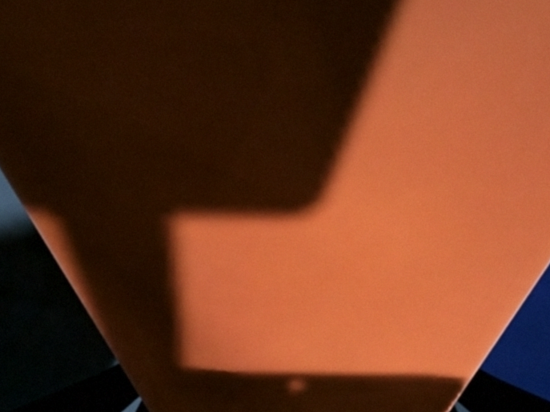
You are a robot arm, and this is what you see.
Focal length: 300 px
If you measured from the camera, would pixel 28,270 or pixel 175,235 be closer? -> pixel 175,235
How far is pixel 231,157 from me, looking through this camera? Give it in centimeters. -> roughly 3.4 cm
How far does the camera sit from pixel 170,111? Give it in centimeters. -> roughly 3.2 cm
